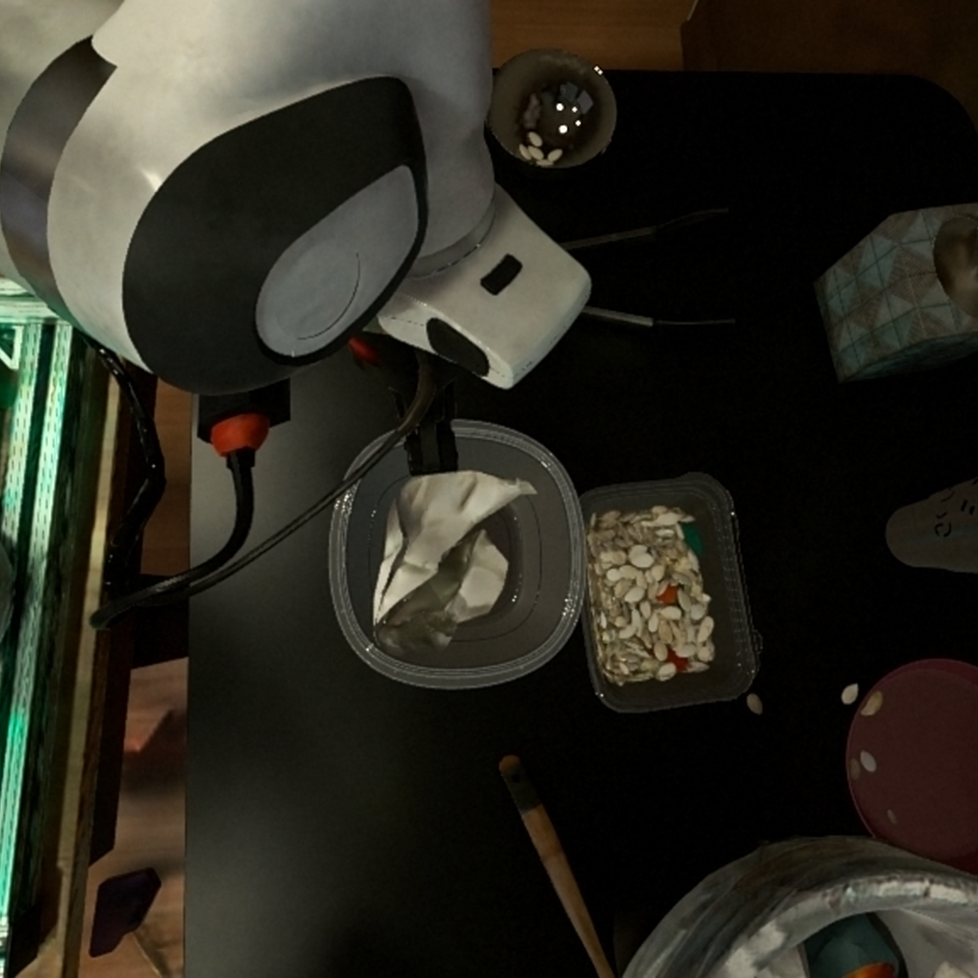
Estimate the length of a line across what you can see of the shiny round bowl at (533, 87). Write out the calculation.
Real span: about 12.7 cm
Opposite edges: (550, 49), (550, 181)
Apparent span = 181 - 49 = 132 px
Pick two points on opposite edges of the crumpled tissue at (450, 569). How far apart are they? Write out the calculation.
Real span: about 12.6 cm
Opposite edges: (437, 646), (468, 470)
Apparent span = sqrt((468 - 437)^2 + (646 - 470)^2) = 179 px
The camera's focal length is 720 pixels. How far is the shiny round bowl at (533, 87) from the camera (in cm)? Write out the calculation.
Depth = focal length * real span / apparent span = 720 * 12.7 / 132 = 69.3 cm
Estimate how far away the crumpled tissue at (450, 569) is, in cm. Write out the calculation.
Depth = focal length * real span / apparent span = 720 * 12.6 / 179 = 50.7 cm
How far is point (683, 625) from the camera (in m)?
0.629
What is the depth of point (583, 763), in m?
0.632
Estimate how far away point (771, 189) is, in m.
0.735
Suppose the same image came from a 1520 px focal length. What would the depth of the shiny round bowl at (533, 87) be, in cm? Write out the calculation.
Depth = focal length * real span / apparent span = 1520 * 12.7 / 132 = 146.2 cm
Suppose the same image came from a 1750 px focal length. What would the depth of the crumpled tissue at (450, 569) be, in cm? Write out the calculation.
Depth = focal length * real span / apparent span = 1750 * 12.6 / 179 = 123.2 cm
